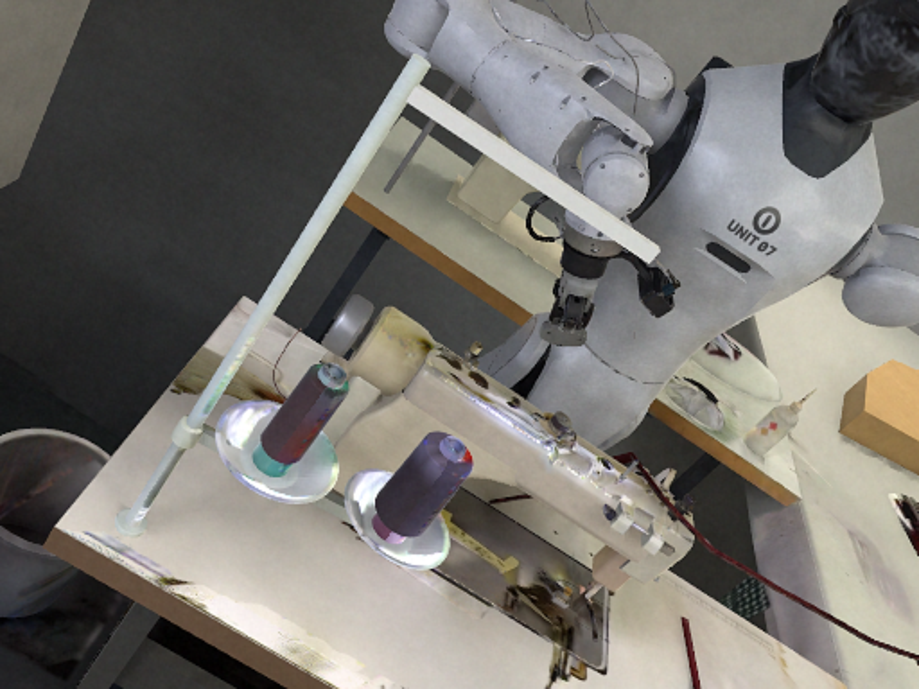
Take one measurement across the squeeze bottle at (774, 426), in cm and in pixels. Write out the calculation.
Actual span ≈ 19.8 cm
Edges: (750, 448), (818, 387)
Span in pixels = √((818 − 750)² + (448 − 387)²) = 91 px
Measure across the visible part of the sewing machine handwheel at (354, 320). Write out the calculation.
Actual span ≈ 7.8 cm
Edges: (333, 353), (368, 301)
Span in pixels = √((368 − 333)² + (353 − 301)²) = 63 px
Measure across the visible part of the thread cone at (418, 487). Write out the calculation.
Actual span ≈ 5.9 cm
Edges: (396, 470), (444, 507)
Span in pixels = √((444 − 396)² + (507 − 470)²) = 61 px
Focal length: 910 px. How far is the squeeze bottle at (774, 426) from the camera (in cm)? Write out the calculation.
Depth = focal length × actual span / span in pixels = 910 × 19.8 / 91 = 198.0 cm
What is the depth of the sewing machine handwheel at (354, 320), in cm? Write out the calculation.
Depth = focal length × actual span / span in pixels = 910 × 7.8 / 63 = 112.7 cm
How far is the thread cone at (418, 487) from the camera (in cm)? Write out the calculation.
Depth = focal length × actual span / span in pixels = 910 × 5.9 / 61 = 88.0 cm
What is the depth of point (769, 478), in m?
2.001
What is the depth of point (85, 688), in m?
1.407
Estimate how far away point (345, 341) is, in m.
1.117
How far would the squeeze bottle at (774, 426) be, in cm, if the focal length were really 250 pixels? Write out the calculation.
Depth = focal length × actual span / span in pixels = 250 × 19.8 / 91 = 54.4 cm
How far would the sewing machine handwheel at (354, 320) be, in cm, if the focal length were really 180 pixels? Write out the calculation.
Depth = focal length × actual span / span in pixels = 180 × 7.8 / 63 = 22.3 cm
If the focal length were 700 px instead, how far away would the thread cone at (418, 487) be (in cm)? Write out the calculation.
Depth = focal length × actual span / span in pixels = 700 × 5.9 / 61 = 67.7 cm
